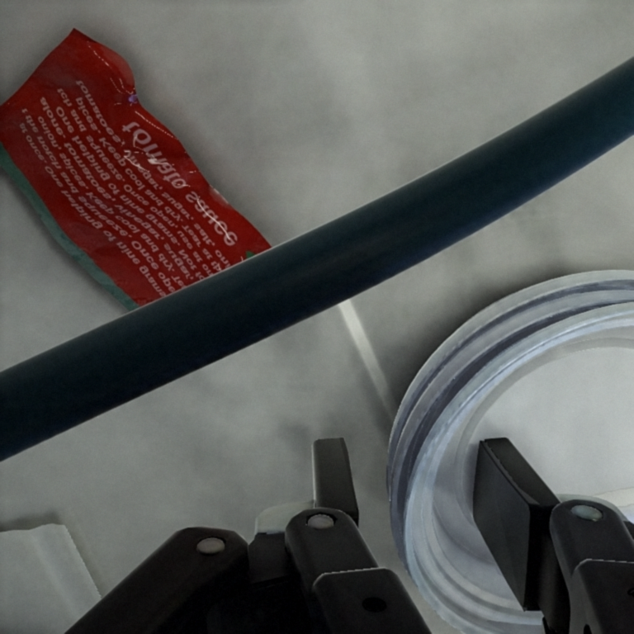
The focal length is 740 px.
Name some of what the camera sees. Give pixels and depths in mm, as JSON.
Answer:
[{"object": "dark teal power cable", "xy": [356, 235], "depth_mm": 79}]

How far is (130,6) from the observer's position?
0.139 m

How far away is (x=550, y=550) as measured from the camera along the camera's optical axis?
5.12 inches

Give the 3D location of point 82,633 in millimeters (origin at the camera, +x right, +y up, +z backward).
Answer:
(-31, -42, -97)

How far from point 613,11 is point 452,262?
0.060 m

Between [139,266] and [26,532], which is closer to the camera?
[139,266]

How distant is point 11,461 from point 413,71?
0.136 meters

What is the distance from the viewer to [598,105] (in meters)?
0.089

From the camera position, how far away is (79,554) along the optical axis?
19.9 cm

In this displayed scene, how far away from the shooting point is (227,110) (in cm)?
14.9

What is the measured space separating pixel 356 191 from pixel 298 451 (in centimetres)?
7.1

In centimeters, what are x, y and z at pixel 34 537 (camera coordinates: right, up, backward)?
(-7.5, -5.9, -19.6)

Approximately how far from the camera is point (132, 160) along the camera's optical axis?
0.141m

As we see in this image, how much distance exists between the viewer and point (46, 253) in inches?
6.37

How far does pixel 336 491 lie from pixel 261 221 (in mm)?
60

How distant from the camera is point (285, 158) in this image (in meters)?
0.155

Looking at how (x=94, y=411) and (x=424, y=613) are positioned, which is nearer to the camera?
(x=94, y=411)
